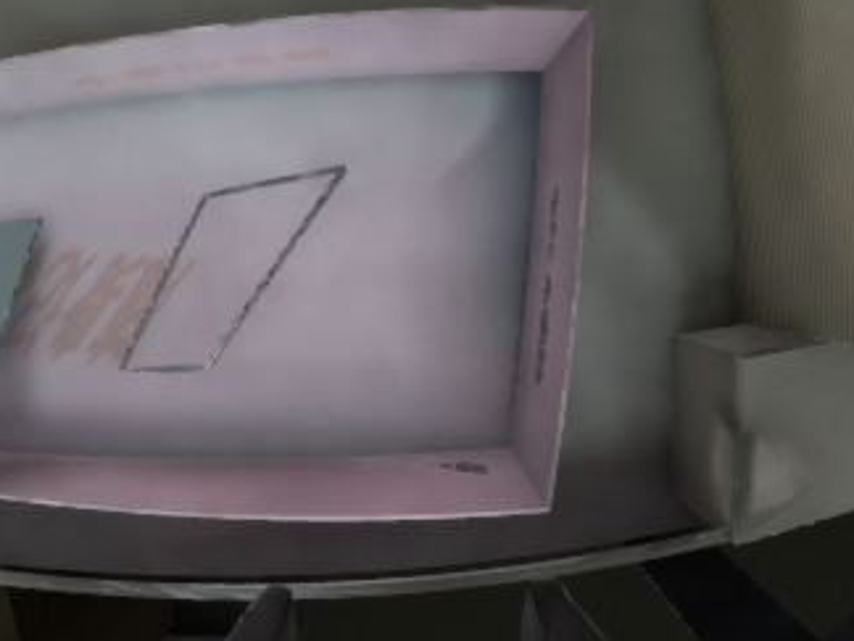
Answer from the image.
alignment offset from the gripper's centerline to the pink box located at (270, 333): left 0.050 meters / down 0.045 meters
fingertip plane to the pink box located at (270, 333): 0.169 meters
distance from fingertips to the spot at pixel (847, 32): 0.206 meters
